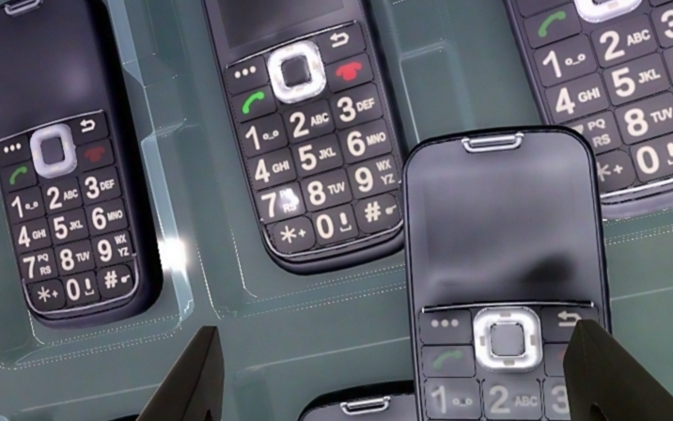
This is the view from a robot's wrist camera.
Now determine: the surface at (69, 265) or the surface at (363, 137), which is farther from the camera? the surface at (69, 265)
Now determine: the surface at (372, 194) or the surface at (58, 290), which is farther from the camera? the surface at (58, 290)
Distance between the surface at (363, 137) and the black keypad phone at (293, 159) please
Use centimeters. 2.4 centimeters
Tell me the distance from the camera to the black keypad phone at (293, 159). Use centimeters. 21.8 centimeters
